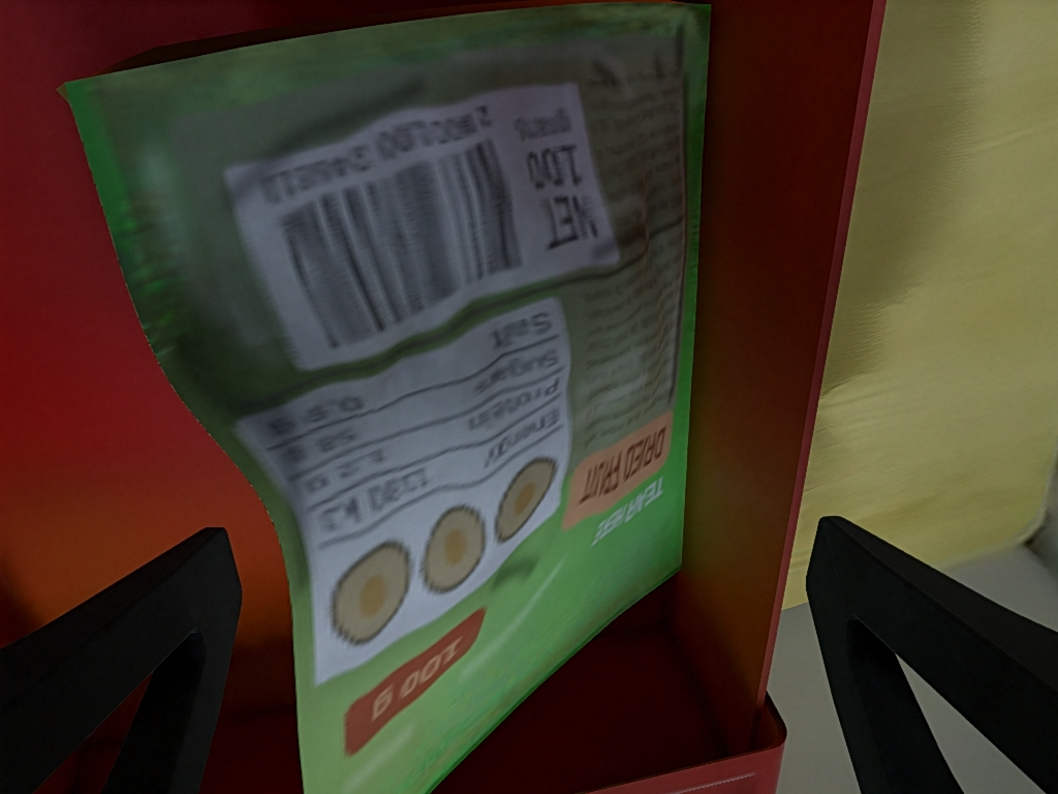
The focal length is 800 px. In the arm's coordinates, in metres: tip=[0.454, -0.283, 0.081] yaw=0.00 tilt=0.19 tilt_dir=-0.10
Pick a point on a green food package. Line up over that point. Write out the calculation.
Green food package: pixel (491, 371)
Spot straight below the gripper: (493, 447)
Error right in the image ≈ 0.000 m
Error up in the image ≈ 0.014 m
Image right, in the arm's axes = (cos(yaw), sin(yaw)) = (cos(0.00), sin(0.00)) = (1.000, 0.000)
Image up, in the arm's axes = (-sin(yaw), cos(yaw)) = (0.000, 1.000)
Move = error right × image right + error up × image up = 0.000 × (1.000, 0.000) + 0.014 × (0.000, 1.000) = (0.000, 0.014) m
Goal = tip + move = (0.454, -0.283) + (0.000, 0.014) = (0.454, -0.269) m
Distance to move = √(0.000² + 0.014²) = 0.014 m
Lined up before moving (within 0.02 m)? 0.014 < 0.02, so yes
